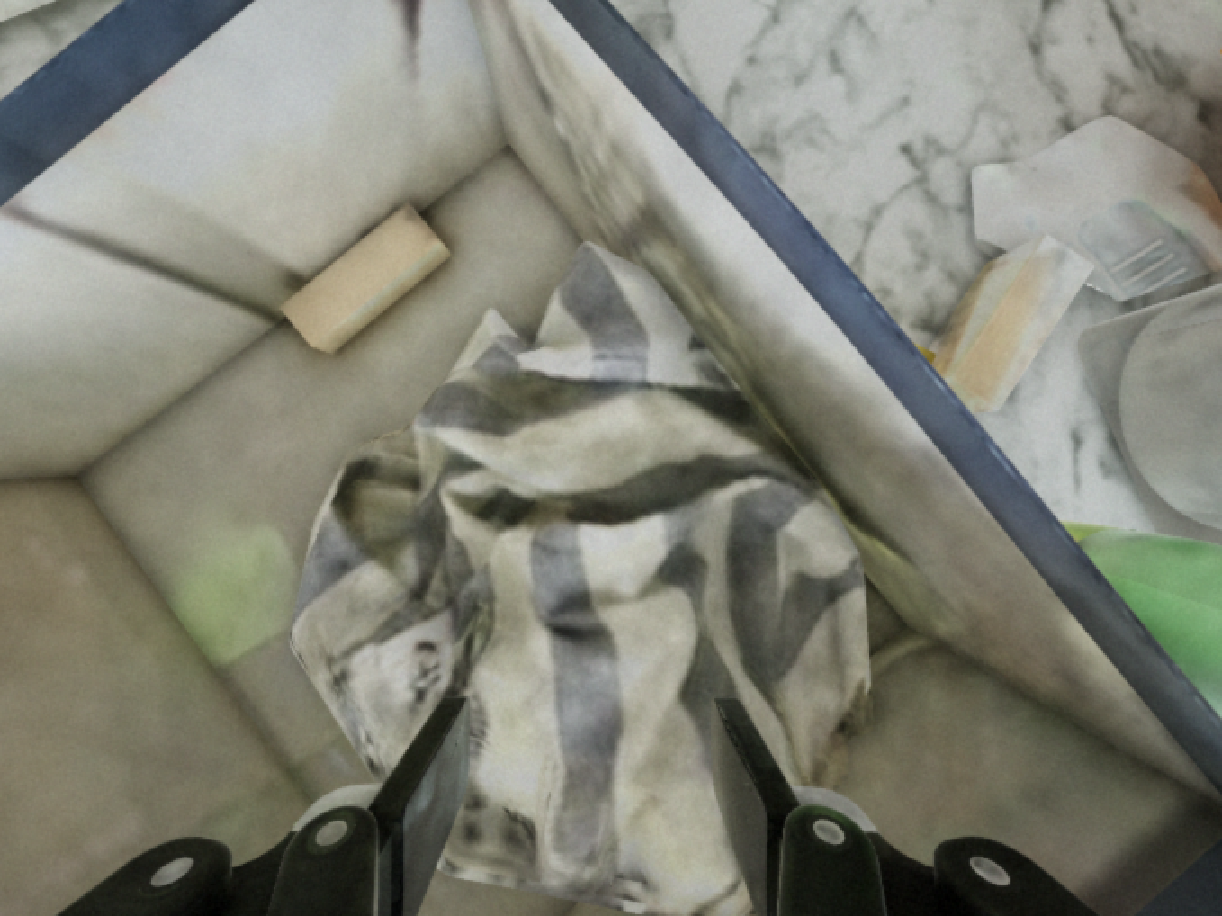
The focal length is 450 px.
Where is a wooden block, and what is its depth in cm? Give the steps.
Position in the image: (405, 263)
Edges: (300, 334), (429, 227)
Apparent span = √((429 − 300)² + (334 − 227)²) = 168 px
Actual span ≈ 7.5 cm
Depth = focal length × actual span / apparent span = 450 × 7.5 / 168 = 20.1 cm
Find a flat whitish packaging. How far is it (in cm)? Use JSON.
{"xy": [1116, 211], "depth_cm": 20.8}
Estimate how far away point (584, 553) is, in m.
0.14
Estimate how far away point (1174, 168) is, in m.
0.21
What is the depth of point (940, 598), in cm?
15.7
